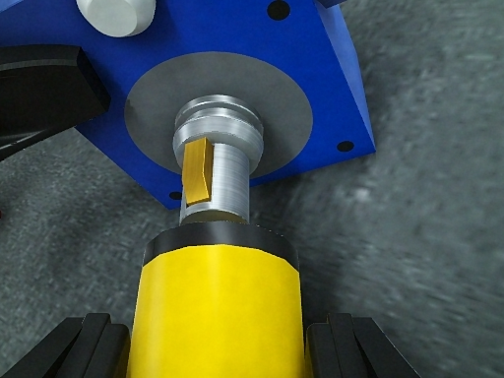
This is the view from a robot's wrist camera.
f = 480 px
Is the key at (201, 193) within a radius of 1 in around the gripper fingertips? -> No.
